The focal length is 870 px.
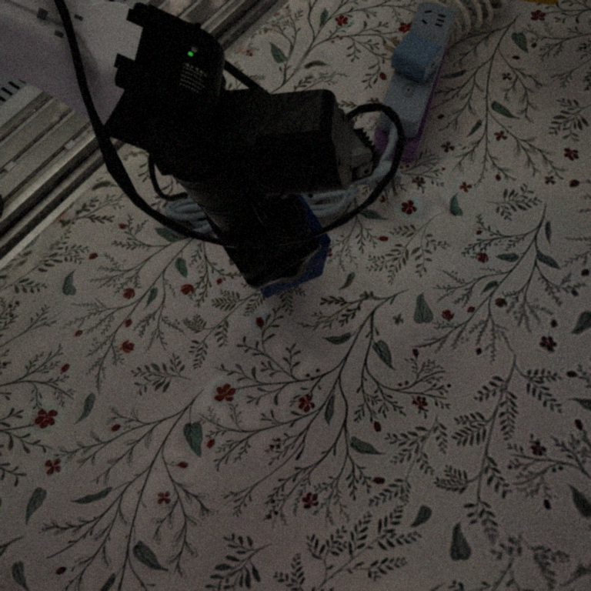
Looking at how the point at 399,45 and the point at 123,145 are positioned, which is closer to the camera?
the point at 399,45

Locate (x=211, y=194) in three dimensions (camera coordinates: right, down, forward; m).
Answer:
(-0.060, -0.072, 0.624)

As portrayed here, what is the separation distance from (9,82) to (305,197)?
392mm

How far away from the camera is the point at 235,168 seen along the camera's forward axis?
61.3 centimetres

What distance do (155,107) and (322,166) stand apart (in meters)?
0.120

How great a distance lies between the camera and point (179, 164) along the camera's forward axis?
22.78 inches

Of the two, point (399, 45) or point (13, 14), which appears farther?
point (399, 45)

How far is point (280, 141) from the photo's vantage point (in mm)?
582

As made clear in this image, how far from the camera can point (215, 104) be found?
1.854ft

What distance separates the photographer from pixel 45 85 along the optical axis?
54.2 centimetres

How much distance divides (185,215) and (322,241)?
179 mm

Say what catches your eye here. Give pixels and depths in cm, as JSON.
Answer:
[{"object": "light blue plug", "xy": [412, 51], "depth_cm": 89.9}]

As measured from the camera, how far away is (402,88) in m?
0.913

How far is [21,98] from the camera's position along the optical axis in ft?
3.190

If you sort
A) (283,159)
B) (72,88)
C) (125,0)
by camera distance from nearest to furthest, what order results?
(72,88)
(283,159)
(125,0)

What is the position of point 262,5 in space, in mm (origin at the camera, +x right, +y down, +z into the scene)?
(-40, -355, 1070)

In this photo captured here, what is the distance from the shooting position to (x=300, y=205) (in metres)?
0.648
